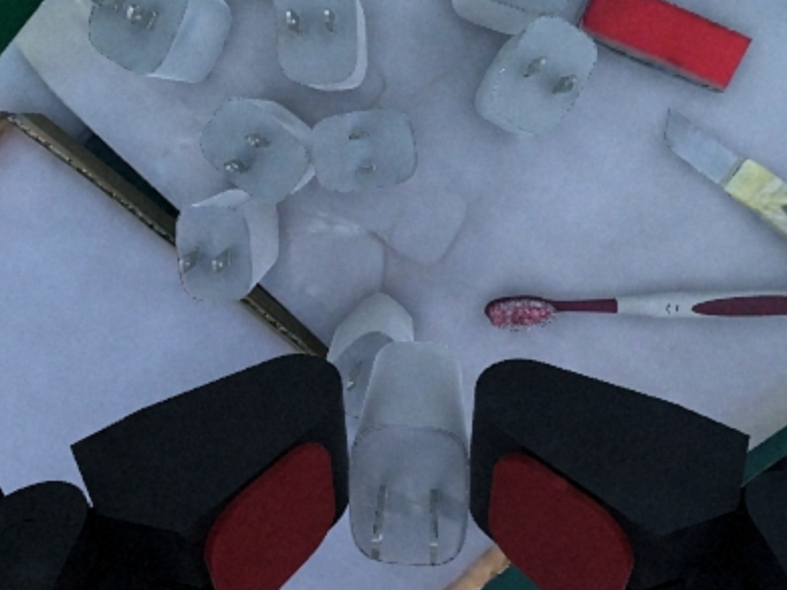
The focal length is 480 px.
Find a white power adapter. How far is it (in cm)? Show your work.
Location: (392, 447)
Edge pixels: (351, 453), (467, 453)
Apparent span = 467 − 351 = 116 px
Actual span ≈ 2.8 cm
Depth = focal length × actual span ÷ apparent span = 480 × 2.8 ÷ 116 = 11.6 cm
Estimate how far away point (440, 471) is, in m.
0.118
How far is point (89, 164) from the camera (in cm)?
23.3
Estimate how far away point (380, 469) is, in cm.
11.9
